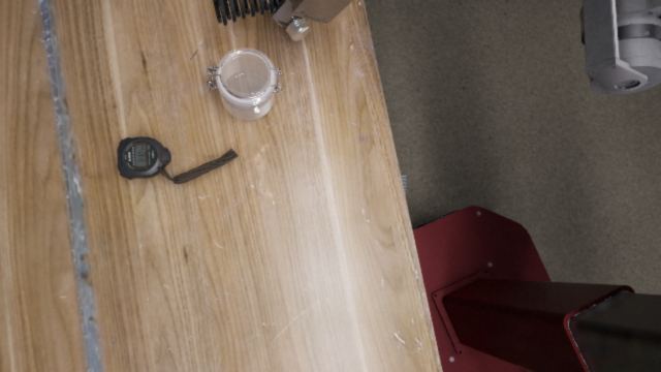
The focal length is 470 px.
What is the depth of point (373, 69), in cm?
75.0
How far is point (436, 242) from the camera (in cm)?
128.4
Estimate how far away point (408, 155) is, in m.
1.657
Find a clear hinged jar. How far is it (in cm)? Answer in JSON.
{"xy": [257, 74], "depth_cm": 63.0}
